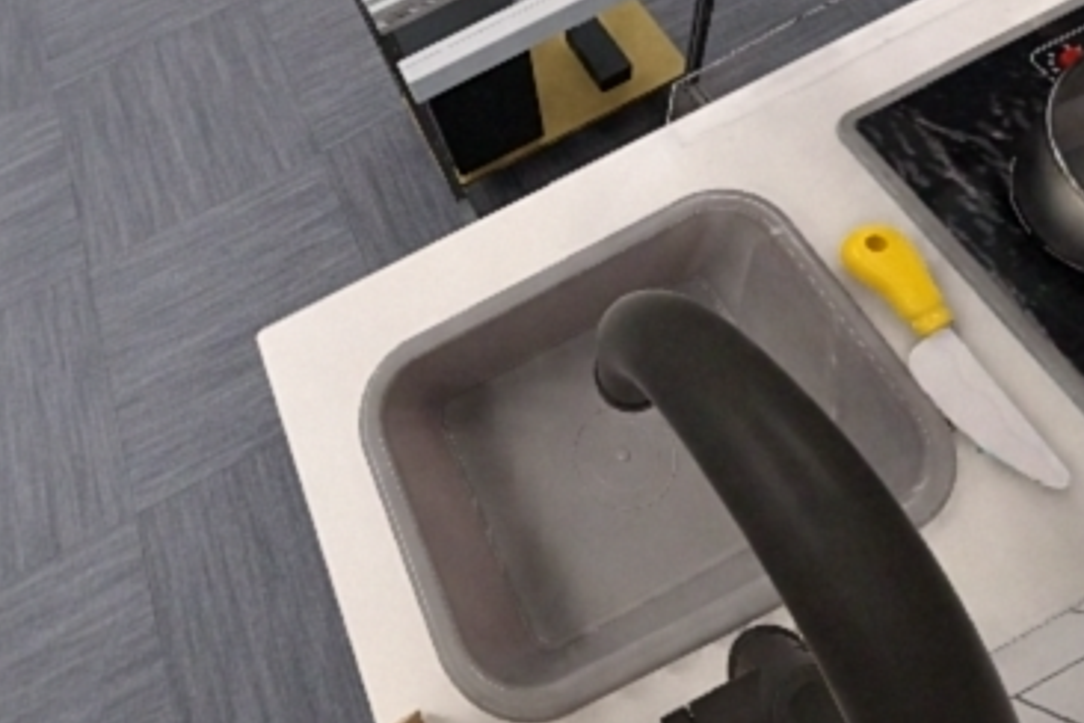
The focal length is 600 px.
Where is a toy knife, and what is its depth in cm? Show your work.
Location: (972, 404)
Edge pixels: (921, 386), (970, 352)
Size in the image = sqrt((970 - 921)^2 + (386 - 352)^2) = 60 px
True size: about 2.7 cm
Distance from the camera = focal length * true size / size in the image = 600 * 2.7 / 60 = 27.0 cm
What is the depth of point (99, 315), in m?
1.121
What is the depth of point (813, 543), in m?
0.088
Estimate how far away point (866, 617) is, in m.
0.084
